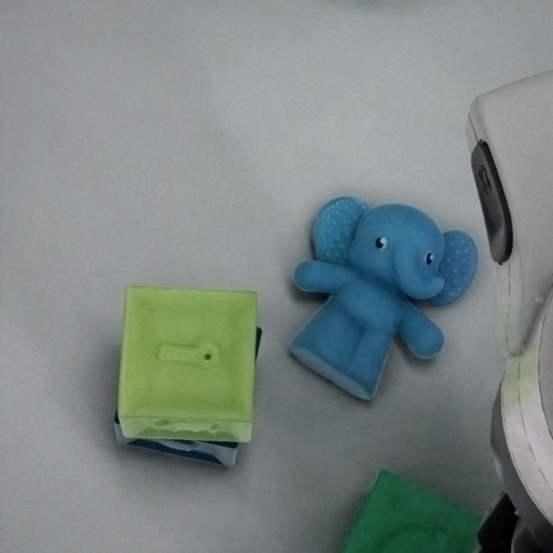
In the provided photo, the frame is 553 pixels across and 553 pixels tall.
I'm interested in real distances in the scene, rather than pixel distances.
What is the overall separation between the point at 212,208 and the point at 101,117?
0.069 meters

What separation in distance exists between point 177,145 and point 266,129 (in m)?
0.043

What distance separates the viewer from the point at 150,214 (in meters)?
0.858

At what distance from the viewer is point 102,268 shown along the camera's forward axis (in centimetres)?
85.0

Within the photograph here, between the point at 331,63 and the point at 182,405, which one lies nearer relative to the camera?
the point at 182,405

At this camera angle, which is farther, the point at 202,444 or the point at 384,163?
the point at 384,163

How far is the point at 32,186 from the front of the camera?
0.858m

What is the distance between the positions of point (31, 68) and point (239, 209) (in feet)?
0.398

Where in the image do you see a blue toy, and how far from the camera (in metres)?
(389,269), 0.825 metres

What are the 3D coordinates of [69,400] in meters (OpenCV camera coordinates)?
(-0.094, 0.057, 0.834)

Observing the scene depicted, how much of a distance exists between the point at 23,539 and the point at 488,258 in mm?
251

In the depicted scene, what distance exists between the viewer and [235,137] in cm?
86.9

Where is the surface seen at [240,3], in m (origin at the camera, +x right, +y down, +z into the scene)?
(-0.017, -0.132, 0.886)

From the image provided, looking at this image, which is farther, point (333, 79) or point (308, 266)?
point (333, 79)

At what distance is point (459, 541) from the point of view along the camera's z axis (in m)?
0.774

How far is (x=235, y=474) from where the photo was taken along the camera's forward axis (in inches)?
32.63

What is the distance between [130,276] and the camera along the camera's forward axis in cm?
85.0

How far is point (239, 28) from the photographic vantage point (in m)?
0.883

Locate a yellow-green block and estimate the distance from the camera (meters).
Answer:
(196,390), 0.731 meters
